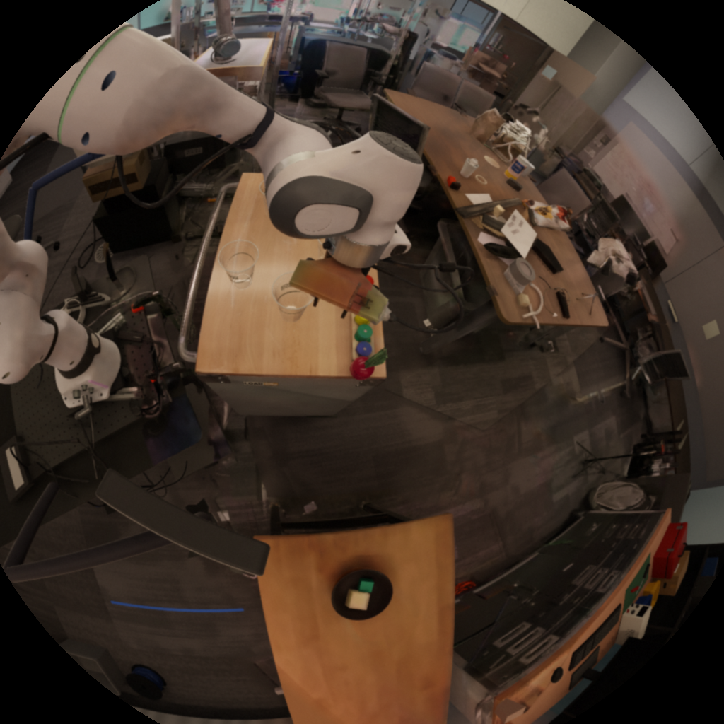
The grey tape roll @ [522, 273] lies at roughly 1118 mm from the camera.
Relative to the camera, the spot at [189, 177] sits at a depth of 222 mm.
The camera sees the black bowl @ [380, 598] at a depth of 616 mm.
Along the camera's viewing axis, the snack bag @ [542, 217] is 1459 mm out.
